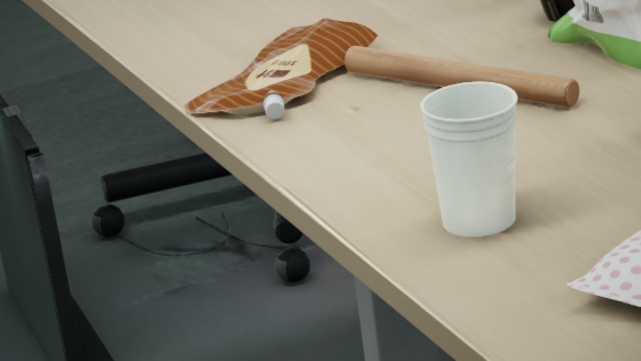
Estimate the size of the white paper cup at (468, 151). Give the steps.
True size ≈ 12.0 cm
Edge pixels: (468, 82), (468, 236)
Size in the image = 236 − 82 = 154 px
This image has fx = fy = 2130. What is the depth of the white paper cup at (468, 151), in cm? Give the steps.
Depth = focal length × true size / size in the image = 2130 × 12.0 / 154 = 166.0 cm
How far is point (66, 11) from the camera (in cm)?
225.5
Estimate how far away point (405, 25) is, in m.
2.085
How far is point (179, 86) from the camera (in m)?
2.007
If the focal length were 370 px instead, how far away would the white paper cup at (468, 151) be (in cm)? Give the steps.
Depth = focal length × true size / size in the image = 370 × 12.0 / 154 = 28.8 cm
